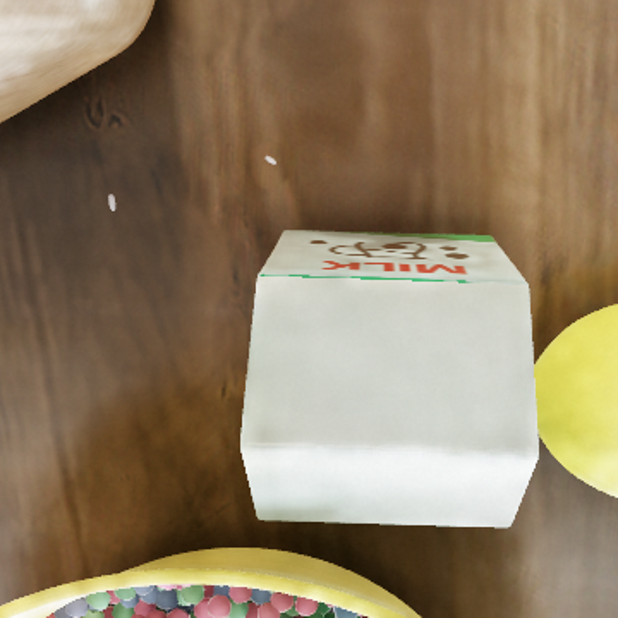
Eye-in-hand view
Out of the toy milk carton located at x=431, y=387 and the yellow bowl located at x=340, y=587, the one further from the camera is the yellow bowl.
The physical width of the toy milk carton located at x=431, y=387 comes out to 0.05 metres.
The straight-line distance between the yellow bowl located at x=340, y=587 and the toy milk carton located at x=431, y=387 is 0.06 metres.
